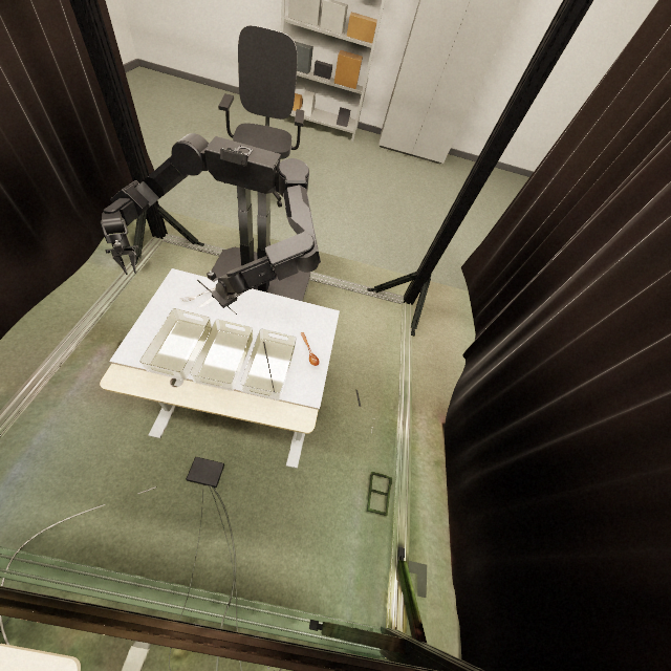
Out of the spot at (217, 199) and the smoky clear plastic bin @ (278, 351), which is closer in?
The smoky clear plastic bin @ (278, 351)
Estimate the distance between the camera and the spot at (210, 474). In cm, please.
154 cm
Tell me the distance between the spot at (419, 368) and the spot at (532, 503). In cm, please.
111 cm
Which object has the greater depth, the spot at (151, 444) or the spot at (351, 425)?
The spot at (351, 425)
How much more depth does the spot at (419, 368) have than the spot at (63, 633)? In cm, please.
100 cm
